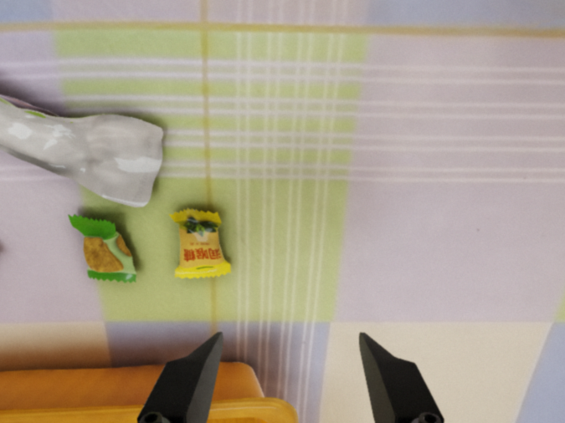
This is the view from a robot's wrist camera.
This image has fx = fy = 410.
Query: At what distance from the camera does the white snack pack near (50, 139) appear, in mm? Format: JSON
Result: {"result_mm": 189}
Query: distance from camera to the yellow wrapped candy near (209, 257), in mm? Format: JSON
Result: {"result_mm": 226}
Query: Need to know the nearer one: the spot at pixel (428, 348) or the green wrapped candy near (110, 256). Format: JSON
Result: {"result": "green wrapped candy near (110, 256)"}
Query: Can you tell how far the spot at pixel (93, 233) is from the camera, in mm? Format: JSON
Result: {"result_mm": 219}
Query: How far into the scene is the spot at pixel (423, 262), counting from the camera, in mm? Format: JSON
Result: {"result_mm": 239}
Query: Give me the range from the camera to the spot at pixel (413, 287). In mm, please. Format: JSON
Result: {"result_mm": 245}
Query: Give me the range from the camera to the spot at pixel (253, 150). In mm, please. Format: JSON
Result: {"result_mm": 212}
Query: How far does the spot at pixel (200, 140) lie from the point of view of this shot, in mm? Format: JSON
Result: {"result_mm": 210}
